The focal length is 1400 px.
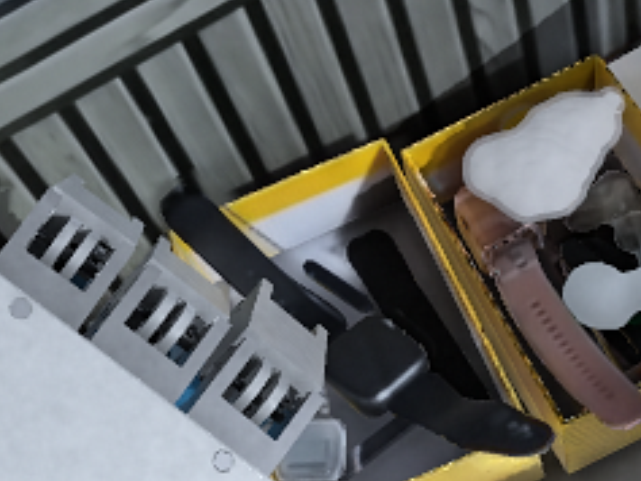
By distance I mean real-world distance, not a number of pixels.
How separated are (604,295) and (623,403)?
0.170 ft

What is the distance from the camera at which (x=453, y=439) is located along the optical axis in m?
0.513

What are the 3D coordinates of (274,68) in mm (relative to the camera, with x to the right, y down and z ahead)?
(-18, -68, 559)

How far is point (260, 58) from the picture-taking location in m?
0.551

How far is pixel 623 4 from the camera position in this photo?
2.081ft

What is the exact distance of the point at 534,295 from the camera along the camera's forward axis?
54.7 cm

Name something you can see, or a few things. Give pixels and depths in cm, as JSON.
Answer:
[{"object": "pink watch", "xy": [601, 390], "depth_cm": 50.8}, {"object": "black smartwatch", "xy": [363, 355], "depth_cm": 56.8}, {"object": "white rounded blob", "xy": [558, 133], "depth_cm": 57.1}, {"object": "yellow box", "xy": [331, 212], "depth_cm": 61.6}]

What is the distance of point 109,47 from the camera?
510mm

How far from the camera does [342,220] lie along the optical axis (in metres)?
0.624

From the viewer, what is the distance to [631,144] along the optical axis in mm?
592

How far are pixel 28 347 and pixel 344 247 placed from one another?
0.296 metres

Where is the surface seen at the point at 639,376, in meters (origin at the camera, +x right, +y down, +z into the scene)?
(0.122, 0.052, 0.532)

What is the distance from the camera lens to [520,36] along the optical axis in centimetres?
61.7
